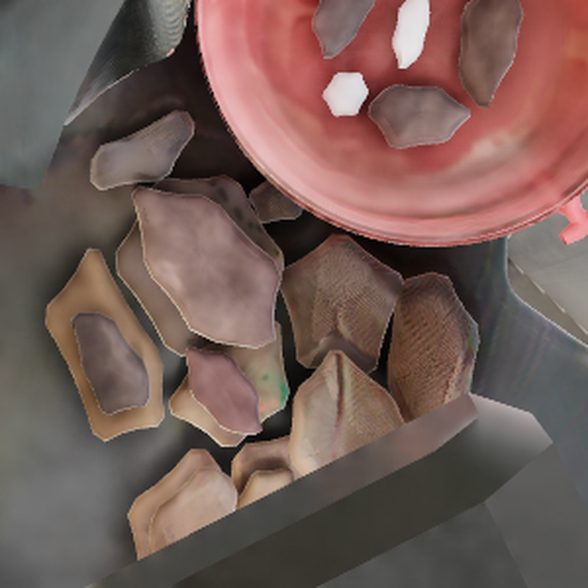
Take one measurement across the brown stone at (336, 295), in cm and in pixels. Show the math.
Real size ≈ 4.1 cm
Edges: (312, 368), (355, 243)
Size in the image = sqrt((355 - 312)^2 + (368 - 243)^2) = 132 px
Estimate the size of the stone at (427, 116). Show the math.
Real size ≈ 3.2 cm
Edges: (368, 116), (470, 116)
Size in the image = 470 - 368 = 102 px
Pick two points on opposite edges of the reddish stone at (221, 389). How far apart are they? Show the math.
Real size ≈ 3.3 cm
Edges: (189, 347), (256, 434)
Size in the image = sqrt((256 - 189)^2 + (434 - 347)^2) = 110 px
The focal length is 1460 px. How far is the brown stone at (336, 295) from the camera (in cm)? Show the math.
Distance from the camera = focal length * real size / size in the image = 1460 * 4.1 / 132 = 45.3 cm
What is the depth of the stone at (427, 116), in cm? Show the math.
Distance from the camera = focal length * real size / size in the image = 1460 * 3.2 / 102 = 45.8 cm
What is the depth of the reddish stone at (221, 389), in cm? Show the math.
Distance from the camera = focal length * real size / size in the image = 1460 * 3.3 / 110 = 43.8 cm
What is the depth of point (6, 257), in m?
0.458
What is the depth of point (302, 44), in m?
0.473
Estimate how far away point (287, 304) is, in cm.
45.8
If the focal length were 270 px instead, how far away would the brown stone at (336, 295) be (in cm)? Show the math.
Distance from the camera = focal length * real size / size in the image = 270 * 4.1 / 132 = 8.4 cm
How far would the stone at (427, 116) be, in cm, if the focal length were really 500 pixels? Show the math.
Distance from the camera = focal length * real size / size in the image = 500 * 3.2 / 102 = 15.7 cm
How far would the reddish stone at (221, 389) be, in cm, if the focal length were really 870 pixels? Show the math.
Distance from the camera = focal length * real size / size in the image = 870 * 3.3 / 110 = 26.1 cm
